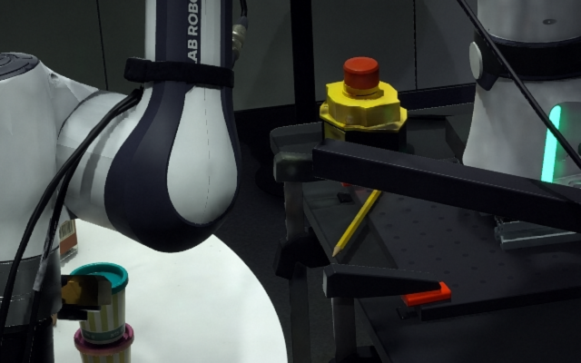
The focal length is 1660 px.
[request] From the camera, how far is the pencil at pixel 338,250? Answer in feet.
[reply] Approximately 4.9 feet
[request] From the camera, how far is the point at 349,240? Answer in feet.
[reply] Approximately 5.1 feet
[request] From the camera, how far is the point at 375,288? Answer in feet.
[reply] Approximately 4.6 feet
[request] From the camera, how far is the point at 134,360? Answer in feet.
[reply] Approximately 4.8 feet
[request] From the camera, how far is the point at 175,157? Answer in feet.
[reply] Approximately 3.6 feet
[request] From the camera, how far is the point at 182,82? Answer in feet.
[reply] Approximately 3.6 feet
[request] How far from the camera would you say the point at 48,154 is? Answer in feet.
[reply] Approximately 3.7 feet
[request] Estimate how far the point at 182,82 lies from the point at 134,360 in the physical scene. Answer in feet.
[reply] Approximately 1.5 feet
